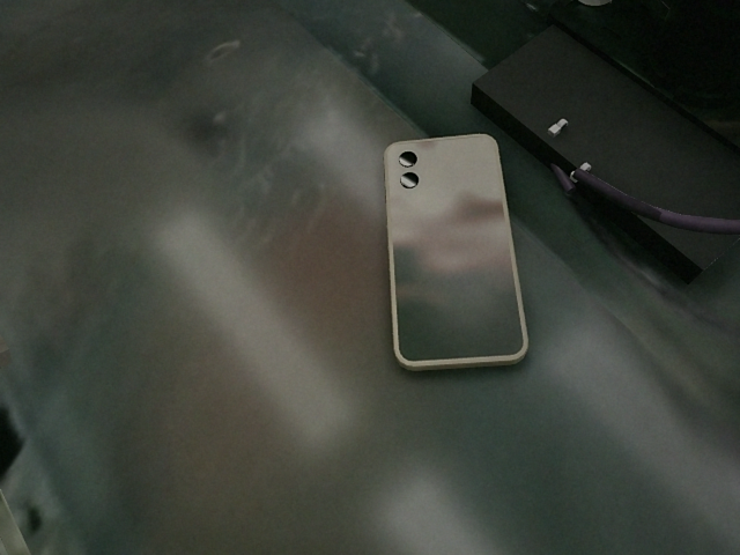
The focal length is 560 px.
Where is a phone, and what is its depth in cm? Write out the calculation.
Location: (444, 227)
Opposite edges: (388, 256), (514, 248)
Size in pixels = √((514 − 388)² + (256 − 248)²) = 126 px
Actual size ≈ 7.4 cm
Depth = focal length × actual size / size in pixels = 560 × 7.4 / 126 = 32.9 cm
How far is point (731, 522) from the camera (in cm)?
27.1
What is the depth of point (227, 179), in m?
0.385
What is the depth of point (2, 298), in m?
0.367
